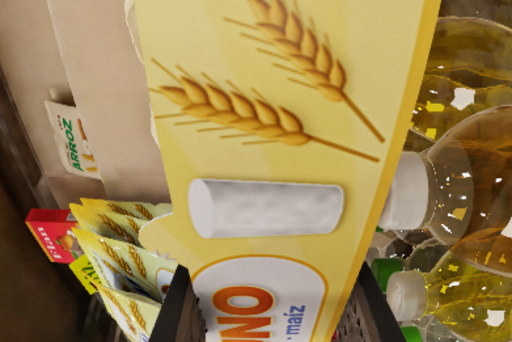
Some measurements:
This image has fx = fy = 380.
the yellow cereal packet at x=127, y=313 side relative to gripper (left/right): left
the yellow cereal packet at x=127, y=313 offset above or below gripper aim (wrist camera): down: 4 inches
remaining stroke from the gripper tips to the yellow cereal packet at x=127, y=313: 3 inches
